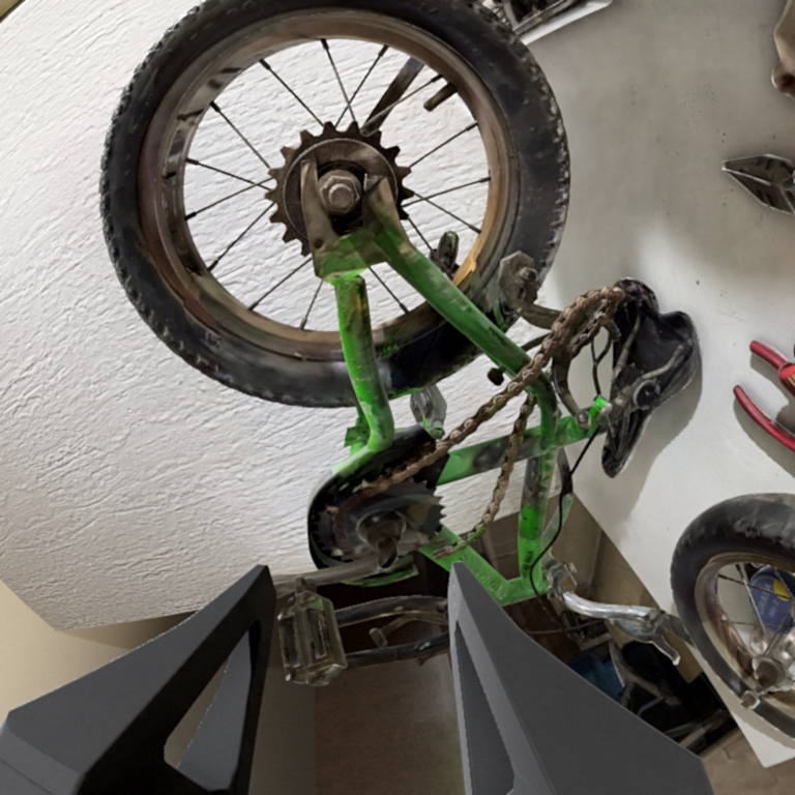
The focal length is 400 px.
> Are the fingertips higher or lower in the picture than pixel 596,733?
Higher.
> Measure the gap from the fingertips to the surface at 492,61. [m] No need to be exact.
About 0.26 meters.
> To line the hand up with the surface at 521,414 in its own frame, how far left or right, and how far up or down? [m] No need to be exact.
0.11 meters right and 0.05 meters down.
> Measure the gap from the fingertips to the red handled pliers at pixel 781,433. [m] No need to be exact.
About 0.31 meters.
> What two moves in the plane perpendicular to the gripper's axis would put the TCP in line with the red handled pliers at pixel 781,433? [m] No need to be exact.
0.29 meters right and 0.02 meters down.
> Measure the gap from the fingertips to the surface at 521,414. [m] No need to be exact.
About 0.25 meters.
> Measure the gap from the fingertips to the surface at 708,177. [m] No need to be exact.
About 0.33 meters.
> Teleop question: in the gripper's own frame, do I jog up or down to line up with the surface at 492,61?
Up.
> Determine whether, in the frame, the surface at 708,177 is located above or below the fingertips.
Above.
